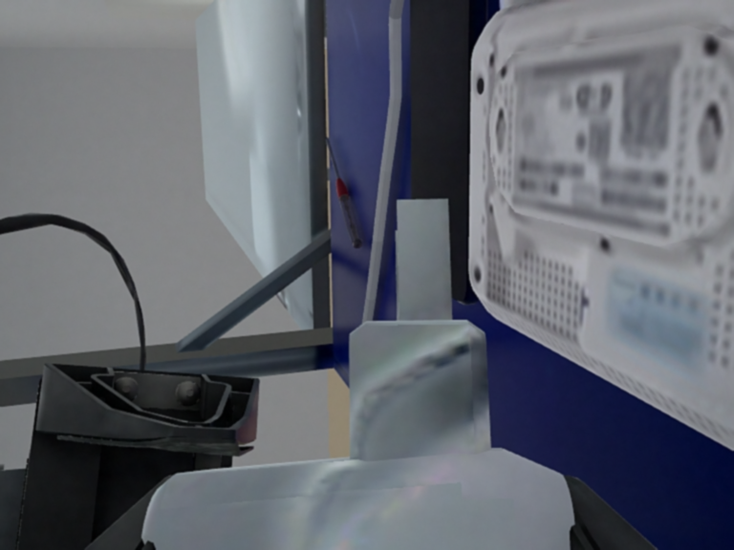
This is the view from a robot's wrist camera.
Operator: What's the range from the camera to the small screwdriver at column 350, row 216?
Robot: About 0.583 m
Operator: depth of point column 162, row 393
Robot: About 0.239 m
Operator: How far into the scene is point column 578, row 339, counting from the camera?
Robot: About 0.230 m
